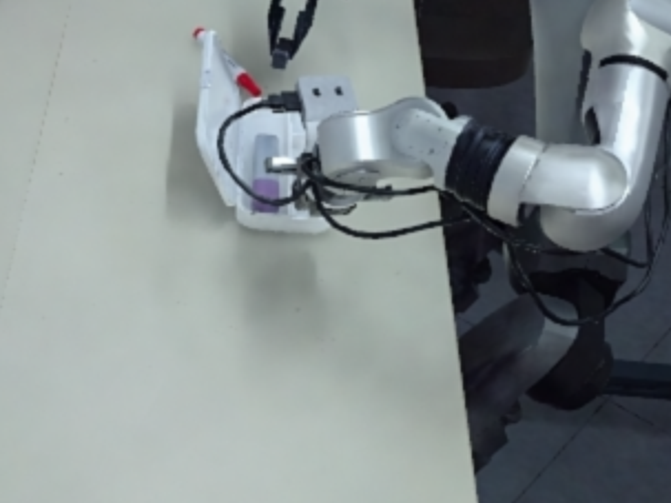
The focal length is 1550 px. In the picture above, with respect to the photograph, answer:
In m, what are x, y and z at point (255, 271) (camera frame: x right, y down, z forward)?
(-0.073, 0.018, 1.420)

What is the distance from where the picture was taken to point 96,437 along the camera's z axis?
1236 mm

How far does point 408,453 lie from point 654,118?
0.333m

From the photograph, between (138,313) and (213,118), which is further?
(213,118)

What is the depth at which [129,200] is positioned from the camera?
4.857 feet

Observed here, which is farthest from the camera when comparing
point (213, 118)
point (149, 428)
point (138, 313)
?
point (213, 118)

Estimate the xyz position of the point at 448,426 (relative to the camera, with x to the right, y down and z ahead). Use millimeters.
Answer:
(94, 146, 1293)

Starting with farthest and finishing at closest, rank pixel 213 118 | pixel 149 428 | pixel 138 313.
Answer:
pixel 213 118 → pixel 138 313 → pixel 149 428

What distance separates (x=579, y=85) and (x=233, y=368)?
0.404m

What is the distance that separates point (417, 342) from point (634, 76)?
31.3cm

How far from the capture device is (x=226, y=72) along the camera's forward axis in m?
1.592

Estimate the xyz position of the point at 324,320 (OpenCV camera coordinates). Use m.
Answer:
(-0.010, 0.061, 1.379)

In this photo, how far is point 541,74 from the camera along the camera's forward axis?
57.01 inches

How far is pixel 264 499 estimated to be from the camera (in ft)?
3.958

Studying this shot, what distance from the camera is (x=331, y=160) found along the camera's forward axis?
1.221m

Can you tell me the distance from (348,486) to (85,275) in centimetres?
32.7

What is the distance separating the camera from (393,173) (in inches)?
48.88

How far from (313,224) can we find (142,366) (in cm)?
24.6

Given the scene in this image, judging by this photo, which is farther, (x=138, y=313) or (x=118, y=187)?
(x=118, y=187)

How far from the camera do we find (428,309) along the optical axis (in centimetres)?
140.8

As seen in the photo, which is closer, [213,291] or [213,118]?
[213,291]

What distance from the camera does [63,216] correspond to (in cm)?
145.0

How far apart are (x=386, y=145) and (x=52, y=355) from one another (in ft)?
1.109
